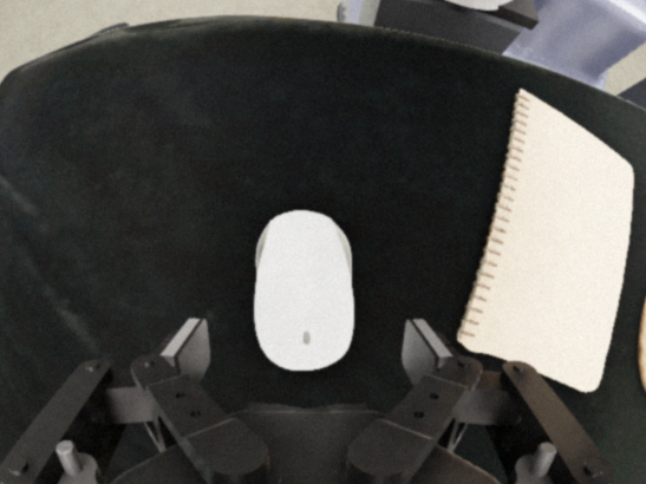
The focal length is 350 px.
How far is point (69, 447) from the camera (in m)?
0.06
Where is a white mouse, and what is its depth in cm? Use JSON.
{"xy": [314, 311], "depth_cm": 19.7}
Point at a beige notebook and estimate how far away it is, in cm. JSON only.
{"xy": [574, 233], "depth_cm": 21.8}
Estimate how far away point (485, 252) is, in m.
0.23
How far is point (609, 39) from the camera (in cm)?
26.7
